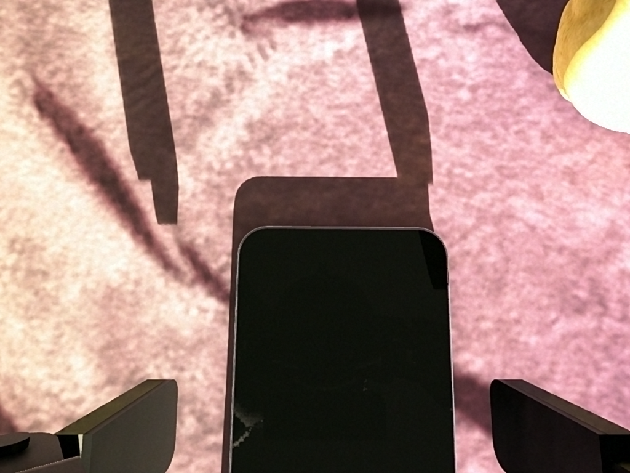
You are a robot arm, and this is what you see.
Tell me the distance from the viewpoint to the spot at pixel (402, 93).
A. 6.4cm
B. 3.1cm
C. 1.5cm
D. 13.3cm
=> D
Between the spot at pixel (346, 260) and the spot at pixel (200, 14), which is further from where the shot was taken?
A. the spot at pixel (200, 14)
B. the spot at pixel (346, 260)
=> A
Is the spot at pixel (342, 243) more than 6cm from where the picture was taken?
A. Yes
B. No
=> A
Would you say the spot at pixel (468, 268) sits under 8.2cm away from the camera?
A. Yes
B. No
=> B
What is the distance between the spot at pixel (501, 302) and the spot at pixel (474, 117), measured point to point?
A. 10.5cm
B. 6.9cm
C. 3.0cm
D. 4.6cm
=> B
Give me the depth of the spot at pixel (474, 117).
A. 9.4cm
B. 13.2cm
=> B
